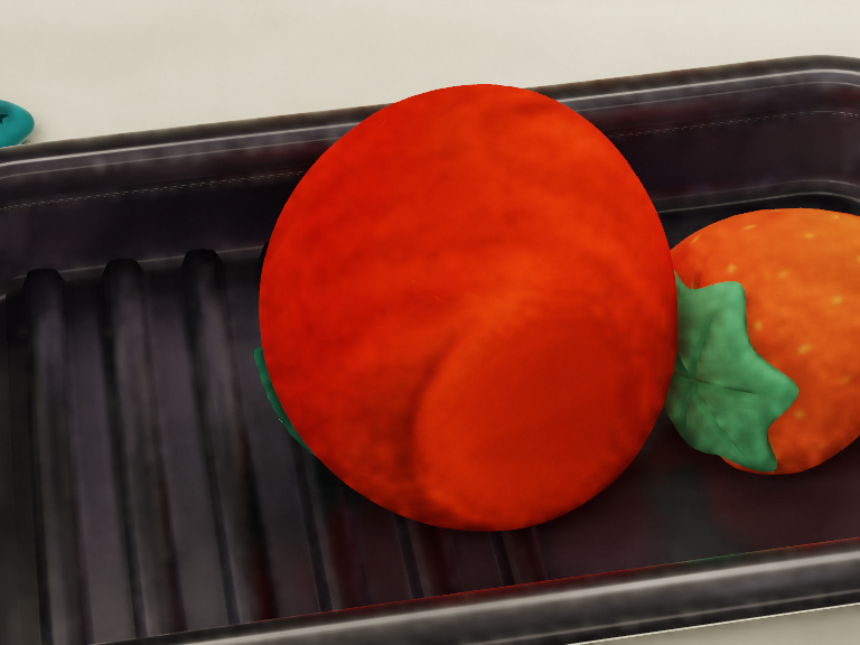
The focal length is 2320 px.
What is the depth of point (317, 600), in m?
0.429
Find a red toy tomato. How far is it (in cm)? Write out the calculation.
Position in the image: (550, 319)
Edge pixels: (447, 528), (491, 84)
Apparent size = √((491 - 447)² + (528 - 84)²) = 446 px
True size ≈ 8.0 cm
Depth = focal length × true size / apparent size = 2320 × 8.0 / 446 = 41.6 cm
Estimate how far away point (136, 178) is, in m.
0.488
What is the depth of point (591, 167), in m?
0.410
